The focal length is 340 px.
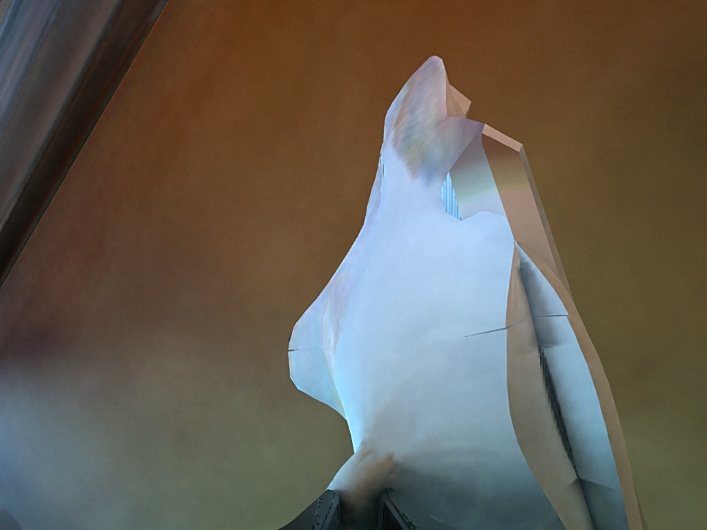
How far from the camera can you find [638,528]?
0.241ft

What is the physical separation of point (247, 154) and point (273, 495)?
0.324 m

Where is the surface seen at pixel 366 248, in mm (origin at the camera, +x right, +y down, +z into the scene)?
(5, -6, 124)

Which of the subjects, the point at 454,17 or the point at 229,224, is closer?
the point at 454,17

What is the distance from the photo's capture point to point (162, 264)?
14.22 inches

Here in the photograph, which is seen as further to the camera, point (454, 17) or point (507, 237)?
point (454, 17)

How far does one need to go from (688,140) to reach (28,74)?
21.17 inches

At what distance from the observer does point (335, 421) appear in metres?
0.299

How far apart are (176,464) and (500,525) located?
1.343 ft

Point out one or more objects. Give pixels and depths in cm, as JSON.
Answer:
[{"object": "crumpled white towel", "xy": [487, 310], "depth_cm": 7.9}]

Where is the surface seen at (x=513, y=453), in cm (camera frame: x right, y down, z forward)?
(3.4, 4.0, 7.3)

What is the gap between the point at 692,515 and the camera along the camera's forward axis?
21.0cm

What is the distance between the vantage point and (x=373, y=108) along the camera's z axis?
0.264 metres

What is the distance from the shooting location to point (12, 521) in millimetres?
523

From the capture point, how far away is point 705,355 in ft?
0.663

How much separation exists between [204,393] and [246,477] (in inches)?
3.67

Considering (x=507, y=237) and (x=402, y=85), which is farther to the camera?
(x=402, y=85)

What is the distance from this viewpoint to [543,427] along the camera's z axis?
0.244 feet
